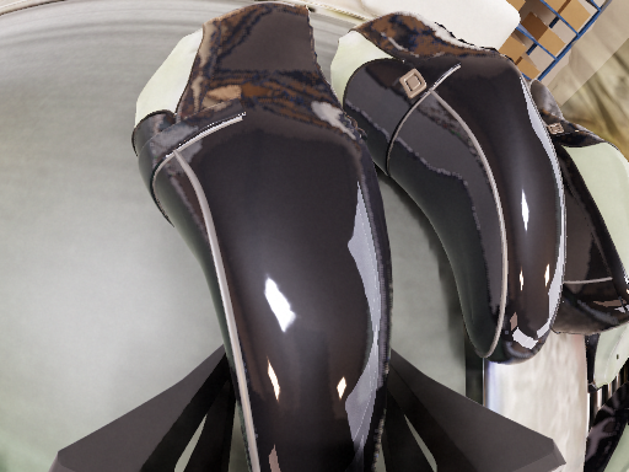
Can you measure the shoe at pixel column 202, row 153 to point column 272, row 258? around 0.038 meters
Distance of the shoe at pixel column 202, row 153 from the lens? around 0.078 meters
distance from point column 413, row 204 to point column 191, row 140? around 0.148 meters
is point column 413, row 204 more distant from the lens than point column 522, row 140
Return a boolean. true
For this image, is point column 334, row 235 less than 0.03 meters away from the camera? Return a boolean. false
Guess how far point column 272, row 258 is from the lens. around 0.065 meters
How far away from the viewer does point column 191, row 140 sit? around 0.080 meters
